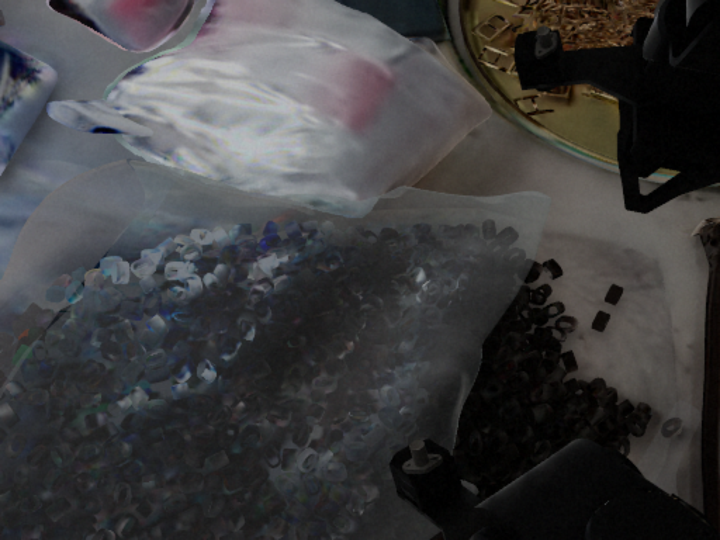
Question: Determine whether the spot at x=599, y=499 is positioned farther from the camera than the round gold tray @ x=589, y=132.
Answer: No.

Question: If I'm looking through this camera, how far away is the spot at x=526, y=62? Report lengths in m.
Answer: 0.915 m or so.

Question: Estimate how far the spot at x=101, y=4 lies from the round gold tray @ x=589, y=132 in the physical scene. Report lengths in m.
Answer: Looks like 0.362 m.

Question: Depth-wise, which is further back, the spot at x=699, y=51 or the spot at x=651, y=10?
Answer: The more distant is the spot at x=651, y=10.

Question: What is the true 3D distance from the spot at x=599, y=499 to the spot at x=262, y=184? Report lengths in m.
Answer: Close to 0.442 m.

